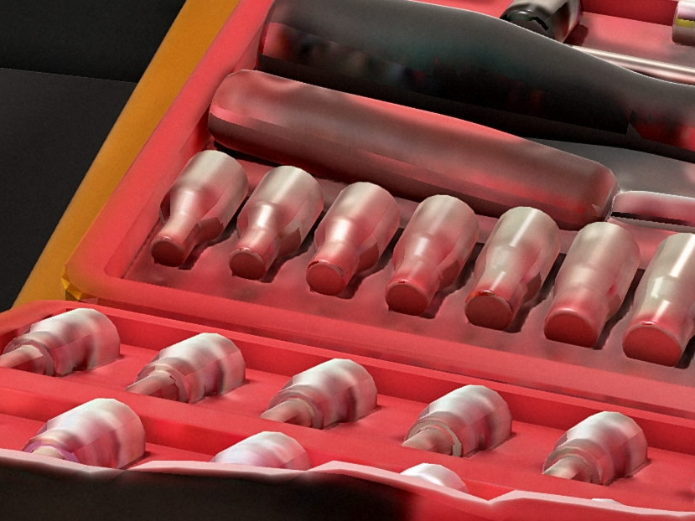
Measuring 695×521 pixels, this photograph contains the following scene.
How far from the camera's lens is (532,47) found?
60.3 centimetres

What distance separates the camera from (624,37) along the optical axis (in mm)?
630

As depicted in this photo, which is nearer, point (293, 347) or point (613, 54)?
point (293, 347)

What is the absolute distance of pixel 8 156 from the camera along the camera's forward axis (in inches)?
64.01

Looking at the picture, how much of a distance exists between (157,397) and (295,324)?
0.178 feet

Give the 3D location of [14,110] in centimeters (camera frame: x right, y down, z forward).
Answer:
(-16.2, -7.3, 165.9)

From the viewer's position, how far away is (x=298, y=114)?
0.59 metres

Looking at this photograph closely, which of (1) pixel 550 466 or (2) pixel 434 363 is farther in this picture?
(2) pixel 434 363

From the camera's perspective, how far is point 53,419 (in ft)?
1.50

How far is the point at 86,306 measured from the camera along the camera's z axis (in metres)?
0.55

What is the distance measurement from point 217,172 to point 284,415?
3.69 inches

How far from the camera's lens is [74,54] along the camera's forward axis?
1.88 m

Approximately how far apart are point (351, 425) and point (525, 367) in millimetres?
43

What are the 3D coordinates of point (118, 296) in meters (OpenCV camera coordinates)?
(-0.037, 0.006, 0.551)

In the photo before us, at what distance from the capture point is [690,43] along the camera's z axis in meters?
0.63

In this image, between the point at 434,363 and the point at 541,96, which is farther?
the point at 541,96

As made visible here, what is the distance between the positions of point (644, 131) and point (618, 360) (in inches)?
2.49

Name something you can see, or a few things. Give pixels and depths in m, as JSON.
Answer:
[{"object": "spinner handle", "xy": [387, 33], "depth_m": 0.605}, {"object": "ratchet", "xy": [241, 116], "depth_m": 0.590}, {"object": "bit socket", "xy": [316, 393], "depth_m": 0.501}]
